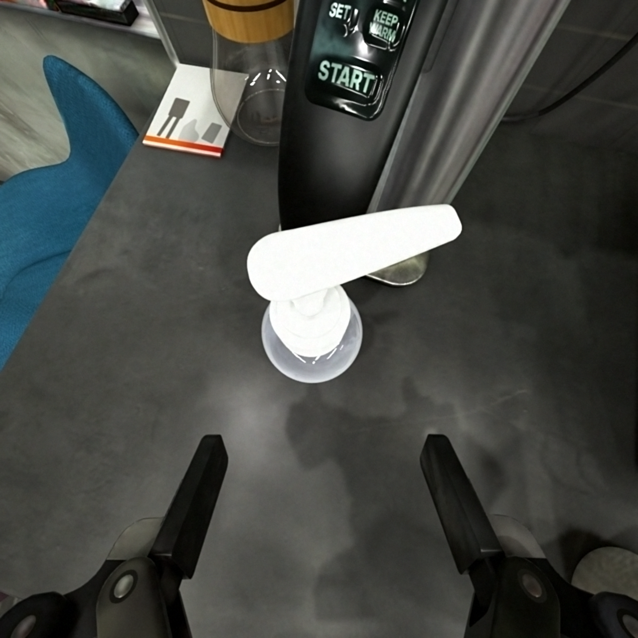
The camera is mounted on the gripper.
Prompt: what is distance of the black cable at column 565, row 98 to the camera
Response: 258 mm

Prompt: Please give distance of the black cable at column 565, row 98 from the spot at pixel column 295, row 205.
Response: 363 mm

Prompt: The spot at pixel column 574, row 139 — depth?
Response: 316 mm

